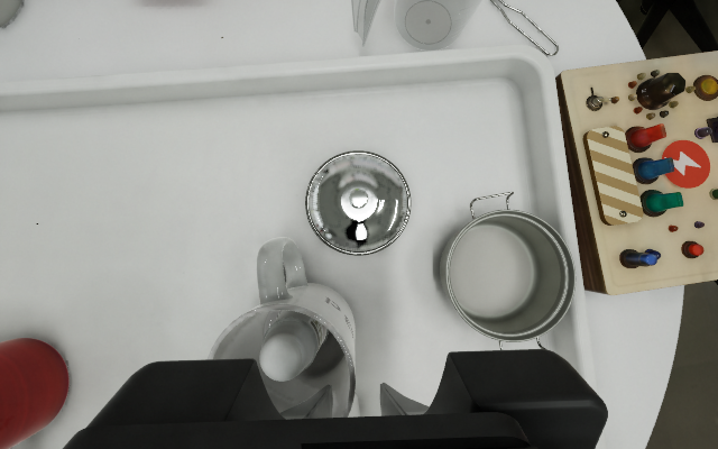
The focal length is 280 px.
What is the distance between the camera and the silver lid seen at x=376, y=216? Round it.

24 centimeters.

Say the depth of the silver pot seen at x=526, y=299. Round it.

24 centimeters.

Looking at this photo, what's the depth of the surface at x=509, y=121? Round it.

26 centimeters.

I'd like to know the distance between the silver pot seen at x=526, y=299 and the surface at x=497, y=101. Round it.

18 centimeters.

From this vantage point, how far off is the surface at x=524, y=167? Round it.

26 centimeters.

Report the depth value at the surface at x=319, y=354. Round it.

23 centimeters.

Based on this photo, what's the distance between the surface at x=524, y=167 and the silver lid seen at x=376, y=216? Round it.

15 centimeters.

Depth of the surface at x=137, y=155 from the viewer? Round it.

25 centimeters.

